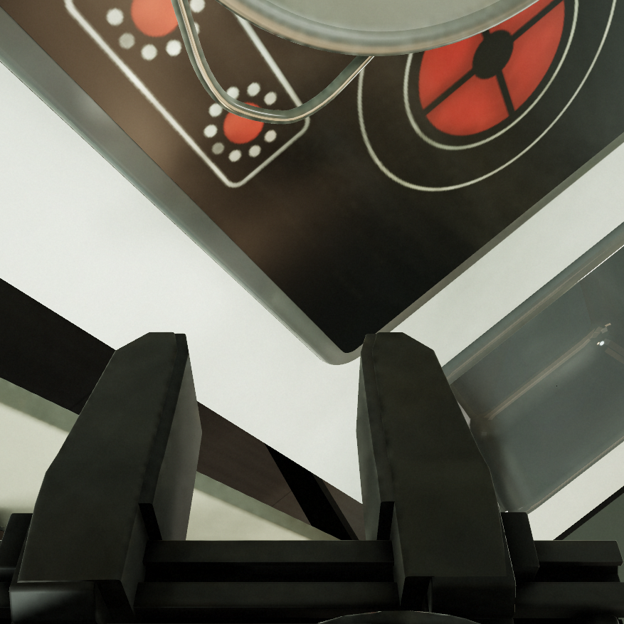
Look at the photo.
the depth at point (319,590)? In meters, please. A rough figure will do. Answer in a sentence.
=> The camera is separated from point (319,590) by 0.10 m.
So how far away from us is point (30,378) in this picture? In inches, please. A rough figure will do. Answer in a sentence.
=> Relative to the camera, point (30,378) sits at a depth of 38 in.
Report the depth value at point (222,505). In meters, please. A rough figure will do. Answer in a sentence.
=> From the lens, point (222,505) is about 0.54 m away.
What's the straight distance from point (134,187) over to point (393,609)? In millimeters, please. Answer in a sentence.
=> A string stretched from point (134,187) to point (393,609) would measure 129 mm.
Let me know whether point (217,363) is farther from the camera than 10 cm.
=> Yep
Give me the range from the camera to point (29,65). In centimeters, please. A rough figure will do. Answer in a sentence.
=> Point (29,65) has a depth from the camera of 15 cm.
